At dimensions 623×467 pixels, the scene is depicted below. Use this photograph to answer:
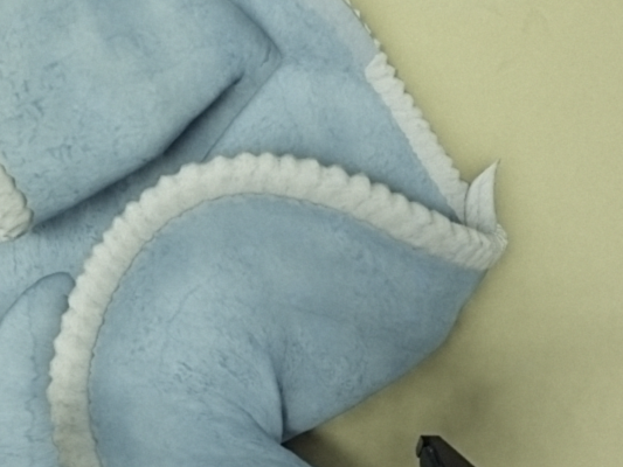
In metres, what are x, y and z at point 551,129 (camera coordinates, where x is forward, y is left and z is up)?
(0.217, -0.071, 0.032)

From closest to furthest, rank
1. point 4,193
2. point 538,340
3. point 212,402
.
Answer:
point 4,193, point 212,402, point 538,340

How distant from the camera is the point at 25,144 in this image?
16.1cm

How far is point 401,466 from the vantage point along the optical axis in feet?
0.700

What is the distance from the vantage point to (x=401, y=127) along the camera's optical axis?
0.678 ft

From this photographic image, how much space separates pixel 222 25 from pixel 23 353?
100 mm

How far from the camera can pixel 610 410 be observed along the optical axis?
0.221m

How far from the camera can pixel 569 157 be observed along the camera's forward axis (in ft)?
0.714

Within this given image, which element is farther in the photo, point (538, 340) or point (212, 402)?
point (538, 340)

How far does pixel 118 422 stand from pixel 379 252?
73mm

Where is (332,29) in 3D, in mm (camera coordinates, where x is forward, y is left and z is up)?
(195, -6, 54)

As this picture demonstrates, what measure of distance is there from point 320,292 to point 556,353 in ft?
0.271

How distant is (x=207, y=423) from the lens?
178mm

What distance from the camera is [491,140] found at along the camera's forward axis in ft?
0.705

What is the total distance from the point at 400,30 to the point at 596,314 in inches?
4.00

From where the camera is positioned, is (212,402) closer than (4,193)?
No

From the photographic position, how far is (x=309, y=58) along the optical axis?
200 mm
